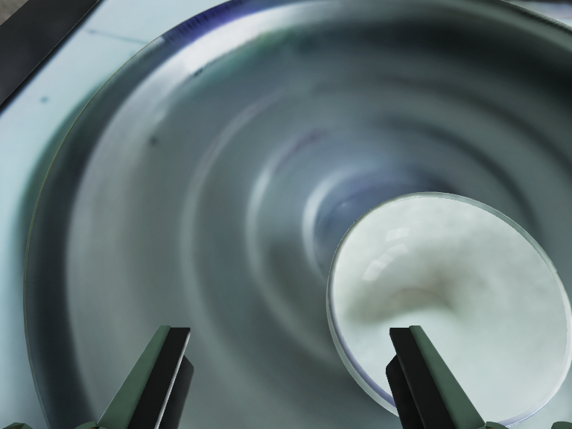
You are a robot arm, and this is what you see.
> Report the distance pixel 208,309 lies ahead of the fingertips along the gripper's heading.
Estimated 10.5 cm.
> How far left/right must the TCP travel to sit in line with pixel 356,122?
Something like 6.6 cm to the right.
> What lateral offset do the fingertips have to make up to be aligned with pixel 208,309?
5.5 cm to the left to line up with pixel 208,309.
> Is the separation between pixel 67,339 and the tool tip below 30 cm? Return a boolean.
True
> Would you say the end effector should go up or down, in its camera view, to point directly at pixel 356,122?
Go up to aim at pixel 356,122.
